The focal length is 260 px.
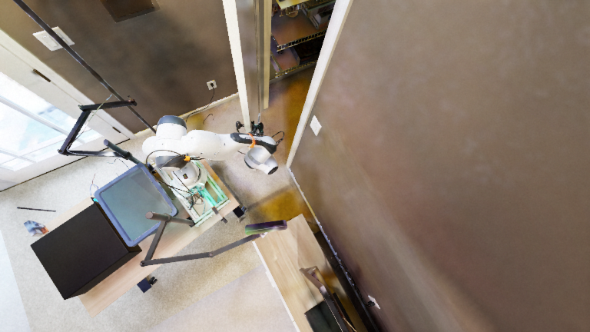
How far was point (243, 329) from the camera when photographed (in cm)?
207.6

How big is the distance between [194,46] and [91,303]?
65.86 inches

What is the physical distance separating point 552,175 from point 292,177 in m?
2.042

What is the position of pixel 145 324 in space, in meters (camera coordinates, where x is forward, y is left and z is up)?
(2.005, 1.162, -1.233)

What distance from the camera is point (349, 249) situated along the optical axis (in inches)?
71.62

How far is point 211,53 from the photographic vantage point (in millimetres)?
1906

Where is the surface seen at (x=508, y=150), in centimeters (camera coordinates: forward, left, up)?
(50.3, -41.7, 3.1)

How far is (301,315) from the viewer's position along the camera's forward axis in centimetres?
173.4

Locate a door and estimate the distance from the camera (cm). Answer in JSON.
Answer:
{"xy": [246, 35], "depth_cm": 107.1}

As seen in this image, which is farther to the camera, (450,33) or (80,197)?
(80,197)

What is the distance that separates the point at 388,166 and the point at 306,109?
584 millimetres

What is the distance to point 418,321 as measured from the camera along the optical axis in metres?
1.296

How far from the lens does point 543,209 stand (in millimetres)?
495

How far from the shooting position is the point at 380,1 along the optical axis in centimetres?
61.8

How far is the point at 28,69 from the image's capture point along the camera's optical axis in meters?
1.358

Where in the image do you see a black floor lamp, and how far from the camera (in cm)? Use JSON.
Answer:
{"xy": [72, 51], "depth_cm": 103.1}

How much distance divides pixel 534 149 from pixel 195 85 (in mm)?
2192

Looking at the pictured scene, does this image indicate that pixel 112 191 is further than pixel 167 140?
Yes

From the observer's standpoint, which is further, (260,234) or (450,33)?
(260,234)
